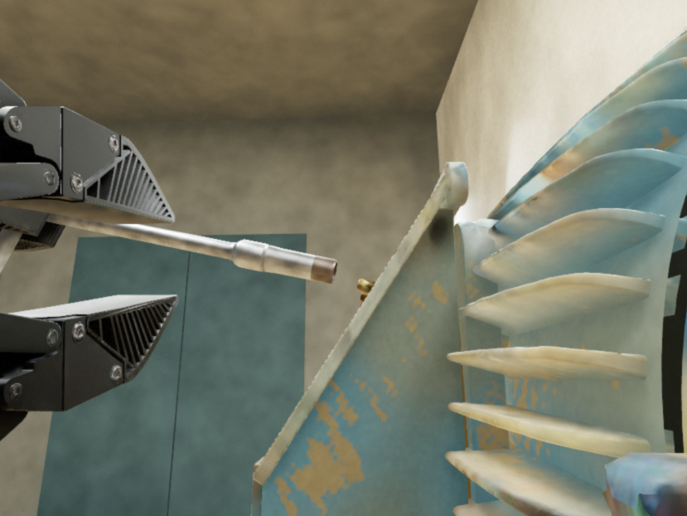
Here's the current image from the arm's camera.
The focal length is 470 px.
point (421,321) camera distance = 178 millimetres
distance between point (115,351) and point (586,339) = 134 millimetres
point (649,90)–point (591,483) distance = 100 millimetres
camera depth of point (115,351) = 144 millimetres
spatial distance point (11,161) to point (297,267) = 119 millimetres
